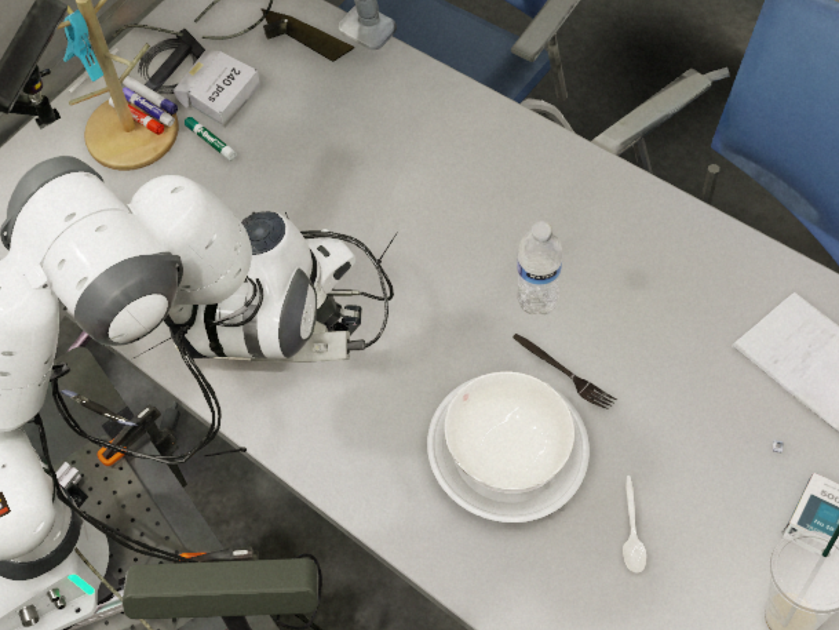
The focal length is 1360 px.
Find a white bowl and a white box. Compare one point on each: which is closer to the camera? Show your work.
White bowl: pixel (514, 410), depth ≈ 195.4 cm
White box: pixel (229, 88), depth ≈ 237.5 cm
Depths: 195.4 < 237.5
Closer: white bowl
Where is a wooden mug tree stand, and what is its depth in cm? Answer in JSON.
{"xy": [130, 145], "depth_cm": 237.0}
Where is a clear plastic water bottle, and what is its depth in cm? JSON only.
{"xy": [542, 295], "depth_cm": 200.8}
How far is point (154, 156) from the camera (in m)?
2.349
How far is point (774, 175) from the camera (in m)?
2.351
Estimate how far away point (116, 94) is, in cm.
230.4
